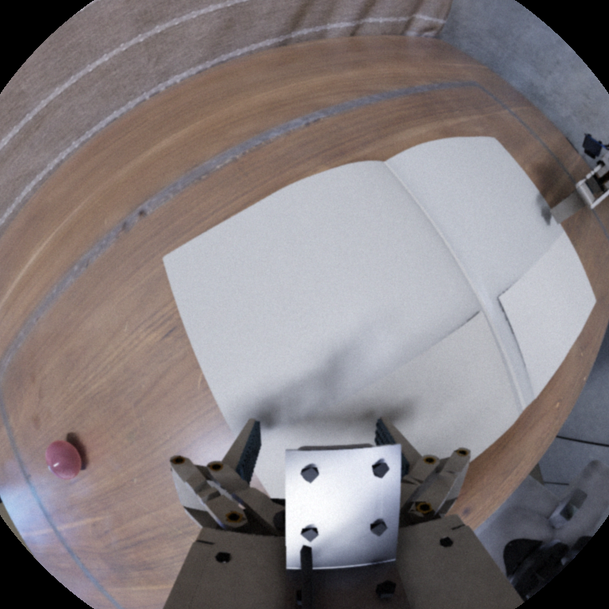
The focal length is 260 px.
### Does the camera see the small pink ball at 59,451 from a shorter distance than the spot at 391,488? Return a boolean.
False

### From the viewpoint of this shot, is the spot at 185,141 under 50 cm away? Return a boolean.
True

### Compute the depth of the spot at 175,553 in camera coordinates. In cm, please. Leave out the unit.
13.8

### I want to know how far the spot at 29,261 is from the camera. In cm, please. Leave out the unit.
21.0

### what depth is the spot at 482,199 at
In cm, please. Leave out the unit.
20.4

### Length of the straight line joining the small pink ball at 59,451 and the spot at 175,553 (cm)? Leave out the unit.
14.7

